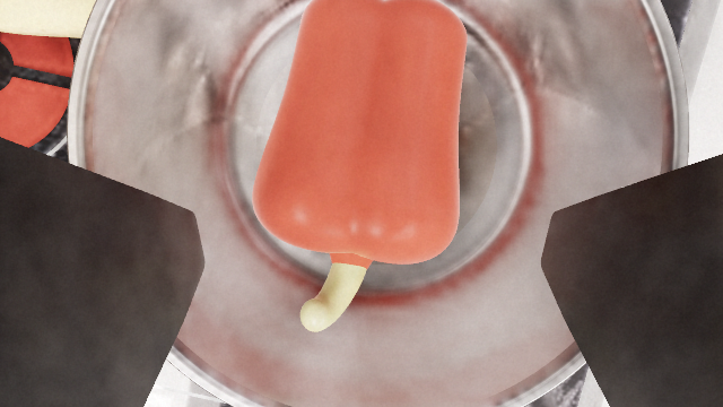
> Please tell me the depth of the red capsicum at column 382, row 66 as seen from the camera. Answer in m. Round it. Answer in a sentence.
From the viewpoint of this photo, the red capsicum at column 382, row 66 is 0.11 m away.
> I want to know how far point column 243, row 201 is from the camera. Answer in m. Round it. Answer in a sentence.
The range from the camera to point column 243, row 201 is 0.15 m.
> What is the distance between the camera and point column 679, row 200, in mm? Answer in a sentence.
Point column 679, row 200 lies at roughly 53 mm from the camera.
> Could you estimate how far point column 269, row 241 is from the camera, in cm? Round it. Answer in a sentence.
The depth of point column 269, row 241 is 15 cm.
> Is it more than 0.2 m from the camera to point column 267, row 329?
no
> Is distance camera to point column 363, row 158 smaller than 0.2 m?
yes
